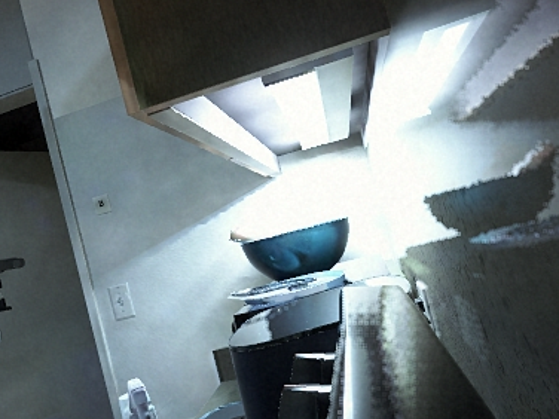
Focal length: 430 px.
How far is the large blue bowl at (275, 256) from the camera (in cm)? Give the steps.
True size ≈ 24.5 cm
Edge pixels: (251, 265), (347, 240)
Apparent size = √((347 - 251)² + (265 - 240)²) = 99 px
Depth = focal length · true size / apparent size = 430 · 24.5 / 99 = 106.4 cm
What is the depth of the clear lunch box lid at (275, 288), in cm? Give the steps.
True size ≈ 18.2 cm
Edge pixels: (231, 298), (317, 280)
Apparent size = √((317 - 231)² + (298 - 280)²) = 88 px
Depth = focal length · true size / apparent size = 430 · 18.2 / 88 = 88.9 cm
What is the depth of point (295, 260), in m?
1.010
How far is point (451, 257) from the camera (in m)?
0.438
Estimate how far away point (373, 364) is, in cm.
21.2
